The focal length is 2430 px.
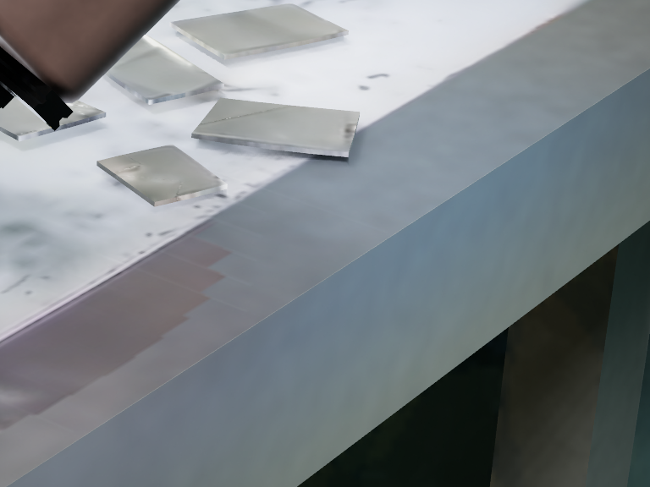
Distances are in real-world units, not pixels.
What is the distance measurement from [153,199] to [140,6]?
0.096 m

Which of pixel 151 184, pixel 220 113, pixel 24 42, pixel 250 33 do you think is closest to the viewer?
pixel 24 42

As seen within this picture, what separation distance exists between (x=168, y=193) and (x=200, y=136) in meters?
0.033

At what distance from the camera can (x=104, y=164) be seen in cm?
55.4

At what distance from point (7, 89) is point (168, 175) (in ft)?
0.310

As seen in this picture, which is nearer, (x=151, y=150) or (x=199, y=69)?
(x=151, y=150)

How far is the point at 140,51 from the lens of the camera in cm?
61.4

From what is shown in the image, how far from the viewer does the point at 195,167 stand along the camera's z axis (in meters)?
0.556

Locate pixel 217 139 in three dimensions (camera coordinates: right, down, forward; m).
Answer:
(-0.025, -0.025, 0.572)

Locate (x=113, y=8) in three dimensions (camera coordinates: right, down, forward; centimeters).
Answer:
(-3.9, -4.3, 44.6)

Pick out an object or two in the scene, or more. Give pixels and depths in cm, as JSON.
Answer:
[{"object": "plate", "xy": [154, 173], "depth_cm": 55.2}]

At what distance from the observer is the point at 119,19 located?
448 mm

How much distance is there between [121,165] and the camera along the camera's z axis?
1.820ft

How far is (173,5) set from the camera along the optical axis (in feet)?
1.509

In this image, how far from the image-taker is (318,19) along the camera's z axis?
2.105 ft

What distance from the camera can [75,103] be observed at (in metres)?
0.583

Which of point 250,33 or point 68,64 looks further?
point 250,33

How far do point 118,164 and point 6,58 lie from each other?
0.321ft
